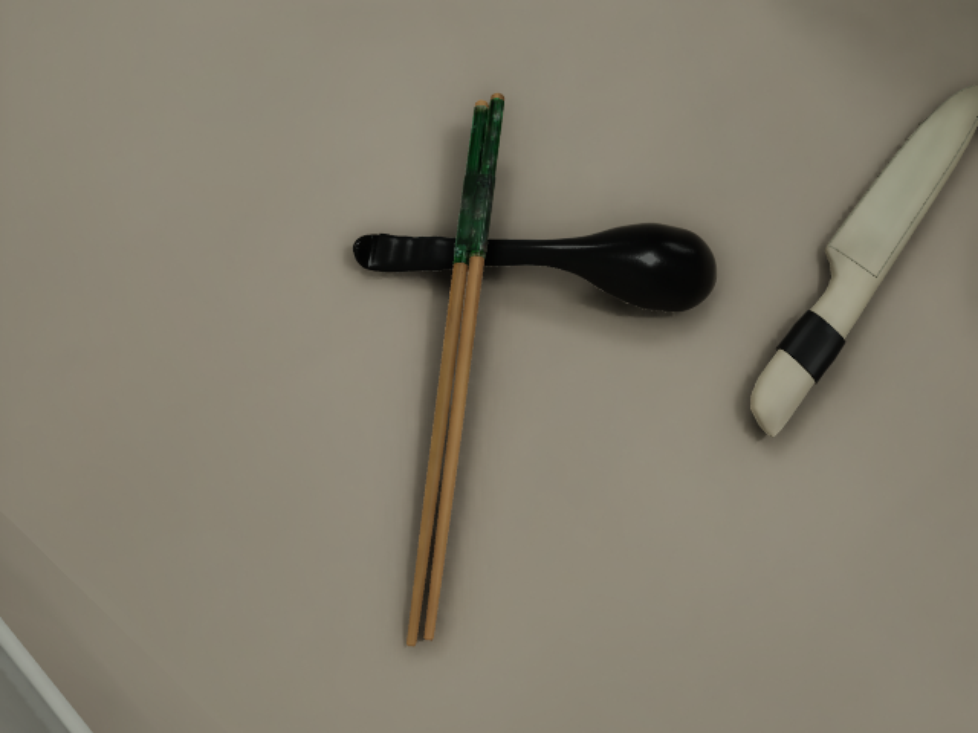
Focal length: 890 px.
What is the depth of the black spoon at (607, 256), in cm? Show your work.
Physical size ≈ 8.9 cm
Opposite edges: (519, 239), (716, 279)
Apparent size = √((716 − 519)² + (279 − 239)²) = 201 px
Depth = focal length × physical size / apparent size = 890 × 8.9 / 201 = 39.4 cm
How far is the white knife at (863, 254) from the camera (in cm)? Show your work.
Physical size ≈ 2.8 cm
Opposite edges: (832, 235), (888, 270)
Apparent size = √((888 − 832)² + (270 − 235)²) = 66 px
Depth = focal length × physical size / apparent size = 890 × 2.8 / 66 = 37.8 cm
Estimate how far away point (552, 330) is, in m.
0.40
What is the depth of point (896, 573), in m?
0.37
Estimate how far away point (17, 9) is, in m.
0.44
